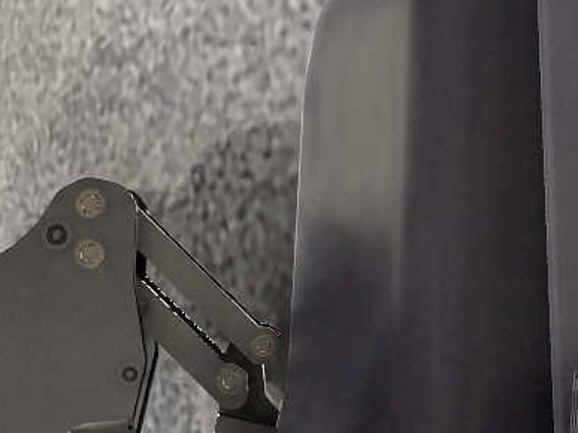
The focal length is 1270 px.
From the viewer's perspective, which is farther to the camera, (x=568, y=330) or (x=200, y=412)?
(x=200, y=412)

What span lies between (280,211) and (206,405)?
5.2 centimetres

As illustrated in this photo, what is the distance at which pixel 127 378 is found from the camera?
0.252 meters

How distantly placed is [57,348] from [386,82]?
9.3cm

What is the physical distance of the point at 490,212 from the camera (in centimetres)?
18.4

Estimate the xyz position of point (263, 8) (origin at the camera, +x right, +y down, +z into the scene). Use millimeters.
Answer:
(-6, -50, 302)

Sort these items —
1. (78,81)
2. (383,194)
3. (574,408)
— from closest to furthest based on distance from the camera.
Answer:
(574,408)
(383,194)
(78,81)

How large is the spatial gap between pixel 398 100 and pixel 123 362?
0.292 ft

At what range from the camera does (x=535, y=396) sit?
183 millimetres

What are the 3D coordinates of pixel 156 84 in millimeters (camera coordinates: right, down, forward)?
(-34, -34, 326)

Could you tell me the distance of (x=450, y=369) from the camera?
0.181m

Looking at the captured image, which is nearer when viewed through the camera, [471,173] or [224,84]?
[471,173]

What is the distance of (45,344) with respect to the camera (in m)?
0.252

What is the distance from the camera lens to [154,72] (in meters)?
0.326

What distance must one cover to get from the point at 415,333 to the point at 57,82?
0.195 metres

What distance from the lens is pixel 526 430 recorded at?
18.2cm

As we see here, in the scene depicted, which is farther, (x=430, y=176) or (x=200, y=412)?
(x=200, y=412)

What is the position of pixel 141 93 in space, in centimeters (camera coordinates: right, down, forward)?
(-3.8, -3.2, 32.9)

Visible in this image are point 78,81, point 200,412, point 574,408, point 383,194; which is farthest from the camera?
point 78,81

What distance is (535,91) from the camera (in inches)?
7.40

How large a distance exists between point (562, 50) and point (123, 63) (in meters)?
0.170

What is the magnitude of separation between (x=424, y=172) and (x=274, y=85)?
117 mm

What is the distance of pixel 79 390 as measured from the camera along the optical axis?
25.2cm
